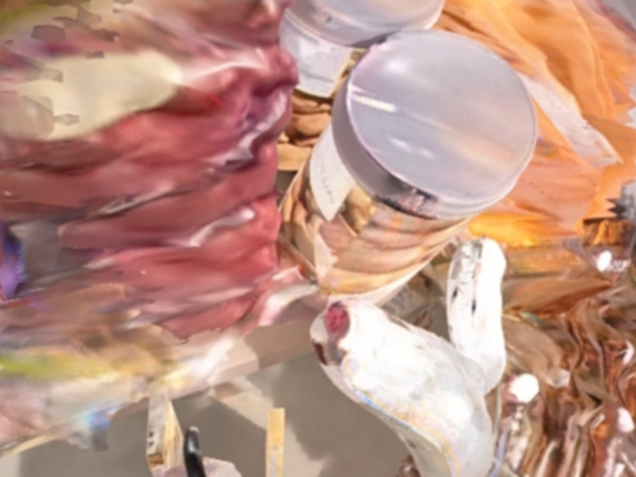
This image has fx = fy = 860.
> Need the closer of pixel [162, 206] and pixel [598, 286] to the camera.
Pixel [162, 206]
> Need the closer of pixel [192, 157] and pixel [283, 26] to the camera.
Pixel [192, 157]
> Need the closer of pixel [169, 280] and pixel [625, 142] to the camera.
Pixel [169, 280]
> Camera-to-pixel [59, 169] range?
Approx. 34.6 centimeters
